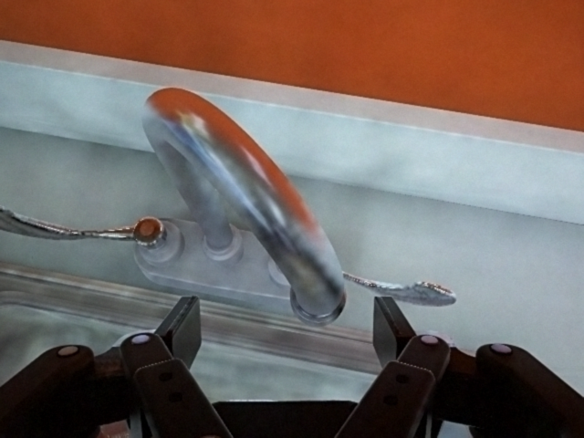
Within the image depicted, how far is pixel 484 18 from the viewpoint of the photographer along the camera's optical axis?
0.213 meters

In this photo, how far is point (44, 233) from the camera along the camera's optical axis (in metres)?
0.283

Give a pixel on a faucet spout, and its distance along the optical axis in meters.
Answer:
[192, 161], 0.119 meters

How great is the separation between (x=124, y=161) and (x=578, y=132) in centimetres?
35.9

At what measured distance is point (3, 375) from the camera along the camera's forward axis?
0.395m

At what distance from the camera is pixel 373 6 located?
0.717ft

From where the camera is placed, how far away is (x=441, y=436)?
1.202 feet

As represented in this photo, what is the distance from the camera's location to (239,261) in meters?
0.326

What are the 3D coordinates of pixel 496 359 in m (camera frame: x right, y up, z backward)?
(0.054, -0.037, -0.111)

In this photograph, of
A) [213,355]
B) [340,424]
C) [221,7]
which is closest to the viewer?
[340,424]

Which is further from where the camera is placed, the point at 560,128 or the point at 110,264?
the point at 110,264

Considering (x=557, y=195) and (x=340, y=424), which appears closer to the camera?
(x=340, y=424)

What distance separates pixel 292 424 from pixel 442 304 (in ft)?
0.605

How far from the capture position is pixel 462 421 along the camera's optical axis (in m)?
0.116

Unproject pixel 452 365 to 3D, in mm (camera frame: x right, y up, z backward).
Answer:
(45, -42, -119)

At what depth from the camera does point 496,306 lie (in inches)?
13.40

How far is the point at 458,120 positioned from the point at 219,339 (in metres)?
0.238

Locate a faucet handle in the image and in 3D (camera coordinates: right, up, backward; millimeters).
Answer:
(150, 240), at (-98, -15, -290)

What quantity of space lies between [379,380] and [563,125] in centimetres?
26.0
